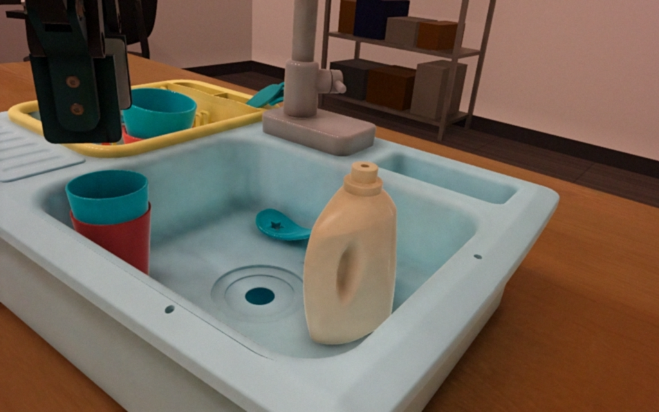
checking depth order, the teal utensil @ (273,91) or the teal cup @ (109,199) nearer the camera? The teal cup
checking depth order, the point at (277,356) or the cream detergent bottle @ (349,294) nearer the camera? The point at (277,356)
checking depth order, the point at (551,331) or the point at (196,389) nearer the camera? The point at (196,389)
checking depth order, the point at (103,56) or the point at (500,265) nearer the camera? The point at (103,56)
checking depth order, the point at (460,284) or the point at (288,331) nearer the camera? The point at (460,284)
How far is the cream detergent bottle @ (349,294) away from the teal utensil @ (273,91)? 22.7 cm
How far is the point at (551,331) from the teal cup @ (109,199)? 30.8 cm
